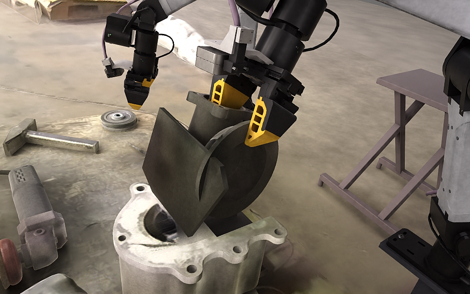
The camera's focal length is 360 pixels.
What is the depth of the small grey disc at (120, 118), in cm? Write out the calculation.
Physical span ≈ 9.8 cm
Endpoints: (100, 118), (136, 118)
Span in the image = 136 - 100 = 36 px
Distance = focal length × physical span / span in the image = 360 × 9.8 / 36 = 98.0 cm
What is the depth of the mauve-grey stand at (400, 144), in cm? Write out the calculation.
Physical span ≈ 43.3 cm
Endpoints: (361, 212), (442, 75)
Span in the image = √((442 - 361)² + (212 - 75)²) = 159 px
Distance = focal length × physical span / span in the image = 360 × 43.3 / 159 = 98.0 cm
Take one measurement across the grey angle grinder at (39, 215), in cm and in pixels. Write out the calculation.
Physical span ≈ 7.4 cm
Endpoints: (18, 219), (60, 213)
Span in the image = √((60 - 18)² + (219 - 213)²) = 42 px
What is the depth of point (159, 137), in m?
0.493
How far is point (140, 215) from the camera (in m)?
0.520
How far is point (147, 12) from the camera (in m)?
0.839
